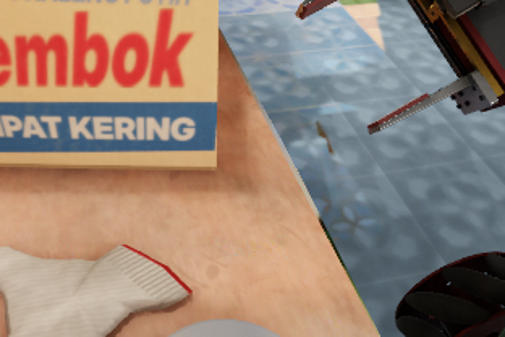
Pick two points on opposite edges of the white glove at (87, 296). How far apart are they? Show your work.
Real size ≈ 12.8 cm
Edge pixels: (3, 297), (187, 295)
Size in pixels = √((187 - 3)² + (297 - 295)²) = 184 px
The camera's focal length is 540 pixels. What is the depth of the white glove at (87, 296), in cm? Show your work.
Depth = focal length · real size / size in pixels = 540 · 12.8 / 184 = 37.6 cm
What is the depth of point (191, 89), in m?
0.433
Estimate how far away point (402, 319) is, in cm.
67.0
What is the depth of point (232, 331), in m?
0.332
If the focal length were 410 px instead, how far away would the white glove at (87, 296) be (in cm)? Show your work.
Depth = focal length · real size / size in pixels = 410 · 12.8 / 184 = 28.5 cm
